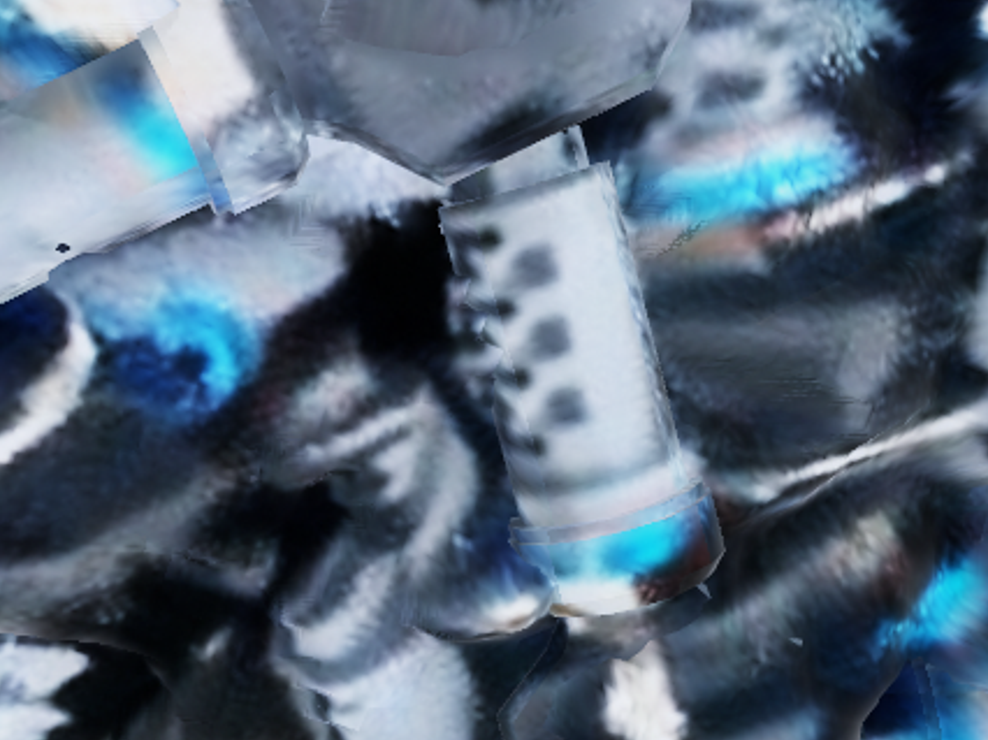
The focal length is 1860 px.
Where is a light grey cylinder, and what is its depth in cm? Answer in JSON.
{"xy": [509, 230], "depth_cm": 12.9}
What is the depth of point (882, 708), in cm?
14.2
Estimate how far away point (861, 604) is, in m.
0.141
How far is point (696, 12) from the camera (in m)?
0.126
